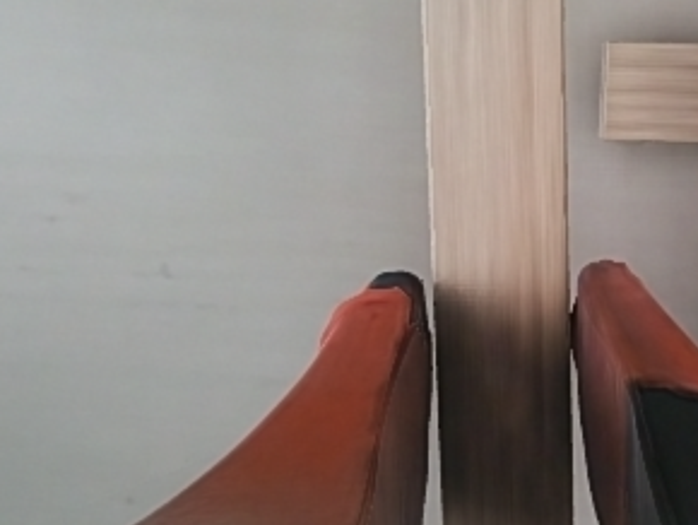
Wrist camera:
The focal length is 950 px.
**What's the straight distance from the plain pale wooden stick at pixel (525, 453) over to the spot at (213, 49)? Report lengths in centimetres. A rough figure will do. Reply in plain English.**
Between the plain pale wooden stick at pixel (525, 453) and the spot at (213, 49), the distance is 10 cm.

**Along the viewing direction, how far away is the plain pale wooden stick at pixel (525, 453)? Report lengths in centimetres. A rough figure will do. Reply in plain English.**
In this image, the depth of the plain pale wooden stick at pixel (525, 453) is roughly 13 cm.

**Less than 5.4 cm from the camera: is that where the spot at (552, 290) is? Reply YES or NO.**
NO

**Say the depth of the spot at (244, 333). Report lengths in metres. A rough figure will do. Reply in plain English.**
The spot at (244, 333) is at a depth of 0.19 m.

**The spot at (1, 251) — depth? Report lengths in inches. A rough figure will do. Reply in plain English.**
In this image, the depth of the spot at (1, 251) is roughly 8 in.

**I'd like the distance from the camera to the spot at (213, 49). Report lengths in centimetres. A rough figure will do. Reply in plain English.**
Looking through the camera, the spot at (213, 49) is about 18 cm away.

